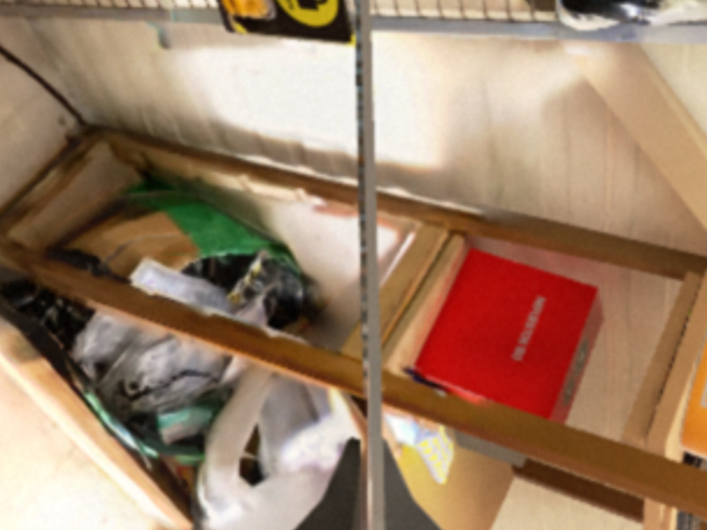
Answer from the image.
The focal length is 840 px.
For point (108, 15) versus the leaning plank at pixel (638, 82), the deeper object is point (108, 15).
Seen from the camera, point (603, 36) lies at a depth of eighty-one centimetres.
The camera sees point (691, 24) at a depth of seventy-six centimetres.
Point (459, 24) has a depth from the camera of eighty-six centimetres.
